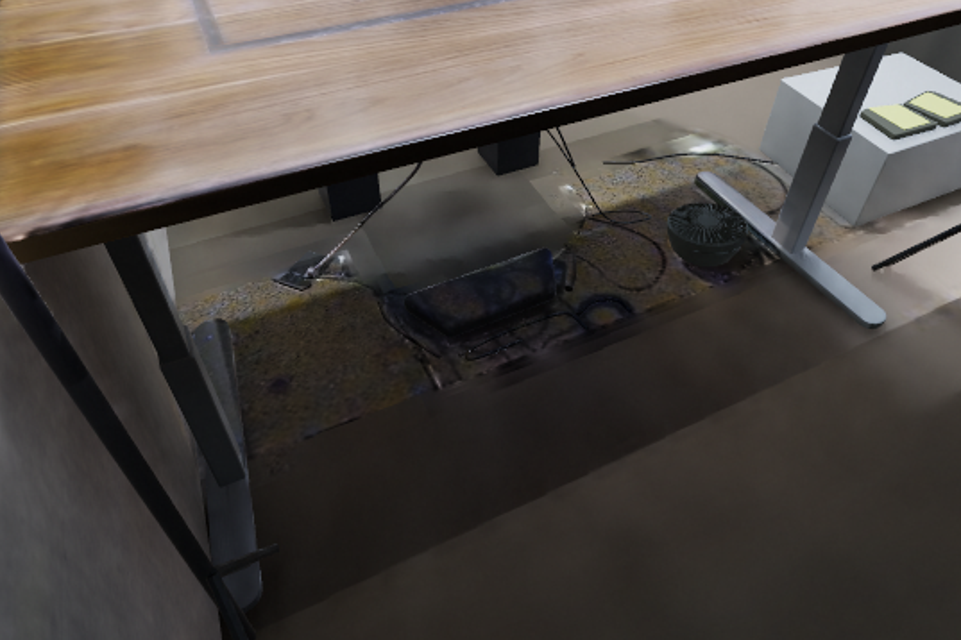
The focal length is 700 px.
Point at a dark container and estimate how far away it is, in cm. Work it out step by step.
Position in the image: (523, 279)
Edge pixels: (418, 319), (554, 273)
Apparent size = √((554 − 418)² + (319 − 273)²) = 144 px
Physical size ≈ 35.0 cm
Distance = focal length × physical size / apparent size = 700 × 35.0 / 144 = 170.1 cm
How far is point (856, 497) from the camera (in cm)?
135.2
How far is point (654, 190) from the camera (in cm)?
206.0
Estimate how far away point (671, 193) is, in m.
2.05
